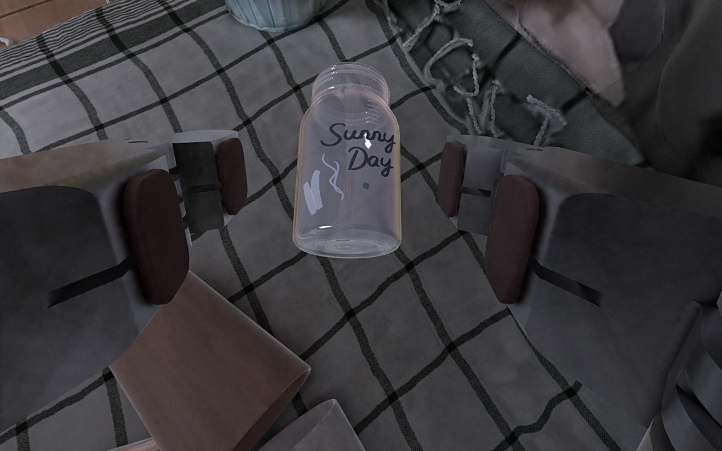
The clear bottle at 366,207 — depth in cm?
17.3
What is the depth value of pixel 246,441 in cm?
18.6
I want the one farther from the camera, pixel 635,231 or pixel 199,341.
pixel 199,341
Pixel 453,345 — depth in cm?
21.6
please estimate depth for pixel 67,418
I need it in cm.
19.6
distance from camera to pixel 138,389 in cm?
14.6
For this image, is pixel 131,15 less than 70 centimeters away from the camera?
Yep.
How much is the distance from pixel 131,15 to pixel 199,341 in cm?
32.8
